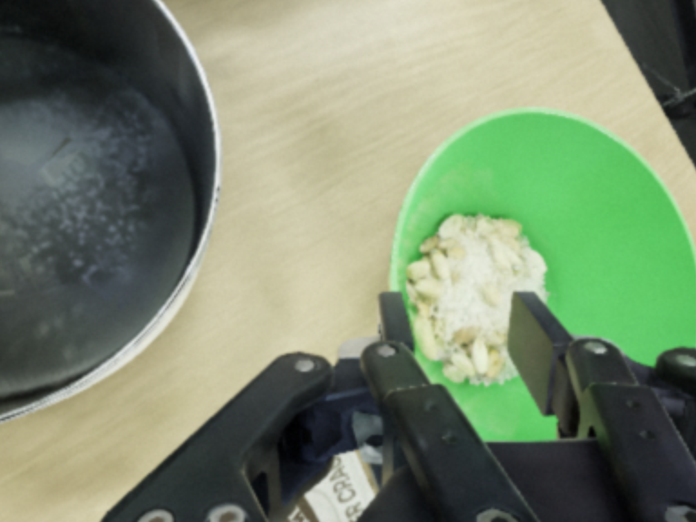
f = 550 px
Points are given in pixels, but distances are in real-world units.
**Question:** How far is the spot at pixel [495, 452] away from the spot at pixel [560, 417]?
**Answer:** About 1.8 in apart.

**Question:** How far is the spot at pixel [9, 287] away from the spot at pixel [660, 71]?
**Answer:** About 62.7 in apart.

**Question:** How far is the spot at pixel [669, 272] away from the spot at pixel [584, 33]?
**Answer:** About 6.8 in apart.

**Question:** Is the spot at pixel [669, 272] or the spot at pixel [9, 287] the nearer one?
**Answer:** The spot at pixel [9, 287].

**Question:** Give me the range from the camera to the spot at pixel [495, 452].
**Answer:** The depth is 3.7 in.

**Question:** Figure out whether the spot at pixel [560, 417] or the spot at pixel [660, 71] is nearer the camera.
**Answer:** The nearer one is the spot at pixel [560, 417].

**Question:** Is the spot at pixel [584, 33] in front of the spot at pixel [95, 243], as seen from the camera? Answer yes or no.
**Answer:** no

